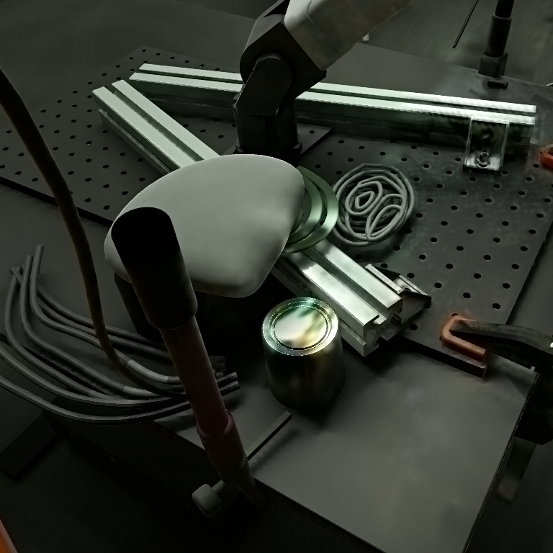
**What's the actual width across the metal container at (313, 337)?**
about 2 in

**What's the overall length of the metal container at (313, 337)?**
about 3 in

**Depth to the metal container at (313, 337), please.**
about 16 in

